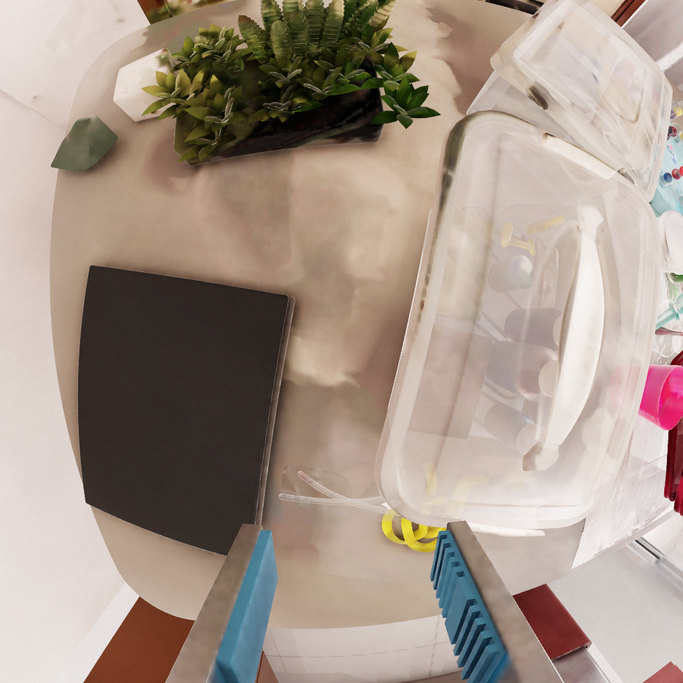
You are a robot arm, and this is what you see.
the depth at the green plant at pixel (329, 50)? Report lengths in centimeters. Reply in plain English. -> Estimated at 19.8 cm.
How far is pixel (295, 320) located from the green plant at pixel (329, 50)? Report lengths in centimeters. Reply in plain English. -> Around 23.6 cm, point to point.
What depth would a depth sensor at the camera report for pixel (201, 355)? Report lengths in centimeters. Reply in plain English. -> Roughly 26.3 cm from the viewpoint.
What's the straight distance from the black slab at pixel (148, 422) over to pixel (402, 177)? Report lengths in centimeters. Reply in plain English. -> Roughly 32.3 cm in a straight line.
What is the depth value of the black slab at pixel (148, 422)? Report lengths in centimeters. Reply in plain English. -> 26.6 cm or so.
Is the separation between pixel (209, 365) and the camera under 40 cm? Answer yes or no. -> yes
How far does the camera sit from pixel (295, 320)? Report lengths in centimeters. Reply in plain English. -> Its depth is about 28.2 cm.
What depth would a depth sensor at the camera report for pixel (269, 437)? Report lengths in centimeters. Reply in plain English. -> Roughly 27.7 cm.
